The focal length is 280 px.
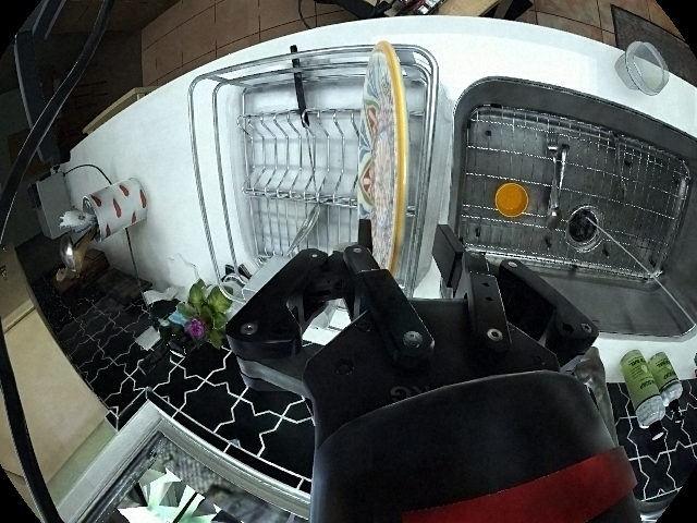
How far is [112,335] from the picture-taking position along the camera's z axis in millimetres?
643

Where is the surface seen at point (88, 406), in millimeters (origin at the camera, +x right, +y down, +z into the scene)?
(-572, 320, 358)

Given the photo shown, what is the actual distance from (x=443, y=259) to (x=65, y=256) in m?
0.844

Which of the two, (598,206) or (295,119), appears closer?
(295,119)

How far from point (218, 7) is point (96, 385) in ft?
6.526

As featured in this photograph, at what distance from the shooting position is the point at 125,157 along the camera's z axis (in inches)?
23.92

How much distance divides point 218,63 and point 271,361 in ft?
1.838

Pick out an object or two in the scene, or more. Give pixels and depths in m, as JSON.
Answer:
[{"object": "plate", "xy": [386, 134], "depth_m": 0.234}, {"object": "silver dish rack", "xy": [209, 241], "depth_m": 0.422}, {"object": "orange bowl", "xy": [505, 196], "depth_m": 0.536}, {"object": "sink grid", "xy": [644, 278], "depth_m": 0.450}, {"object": "metal utensil", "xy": [312, 220], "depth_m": 0.393}]

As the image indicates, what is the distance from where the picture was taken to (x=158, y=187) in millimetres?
605

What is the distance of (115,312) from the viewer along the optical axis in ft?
2.457

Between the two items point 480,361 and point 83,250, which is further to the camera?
point 83,250

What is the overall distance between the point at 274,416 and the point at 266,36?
65.83 inches

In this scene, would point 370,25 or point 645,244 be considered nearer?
point 370,25

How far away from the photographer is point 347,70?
0.337 meters

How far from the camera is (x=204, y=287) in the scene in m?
0.518

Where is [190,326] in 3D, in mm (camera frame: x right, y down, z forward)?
(-315, 129, 481)

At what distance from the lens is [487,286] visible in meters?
0.095

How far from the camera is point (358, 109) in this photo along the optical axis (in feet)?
1.077
